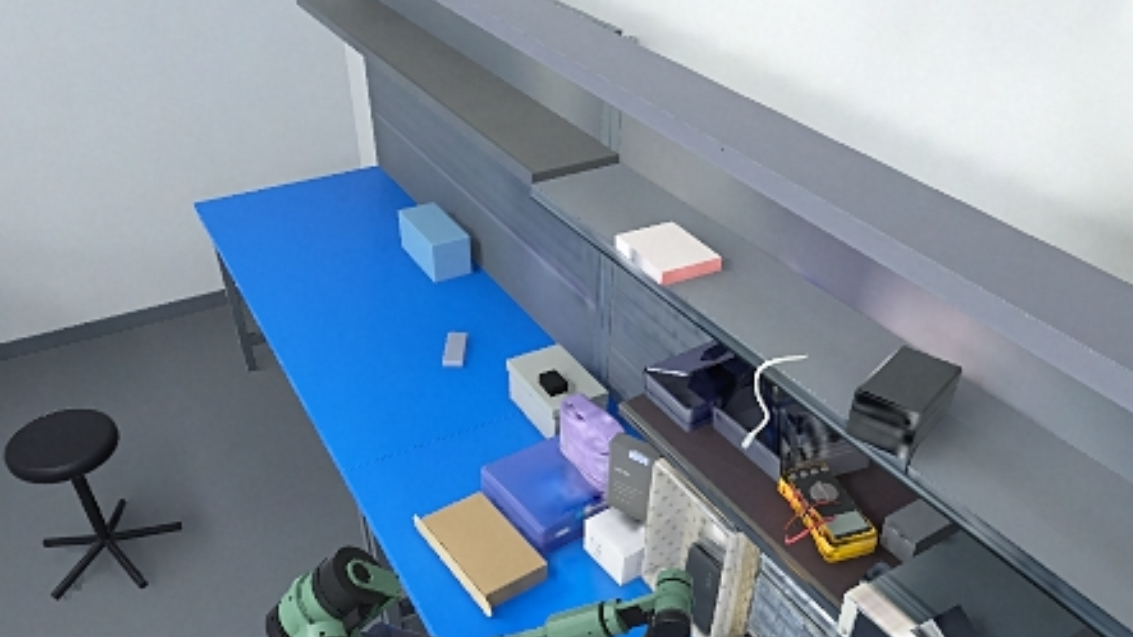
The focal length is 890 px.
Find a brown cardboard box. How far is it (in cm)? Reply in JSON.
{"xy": [487, 574], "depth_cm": 192.2}
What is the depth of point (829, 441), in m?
1.489
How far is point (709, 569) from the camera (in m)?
1.732
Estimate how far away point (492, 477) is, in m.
2.108
